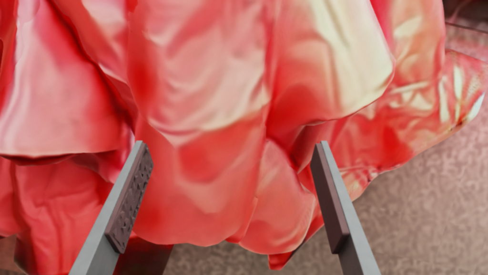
(1) Estimate the left/right move needed to align the gripper with point (39,154). Give it in inches. Round it.
Solution: Left by 6 in
(2) What's nearer the fingertips, point (361,116) or point (327,257)?
Solution: Point (361,116)
(3) In this picture, how far from the camera is point (39,154)? Give it in inches. Round it.
Solution: About 8 in
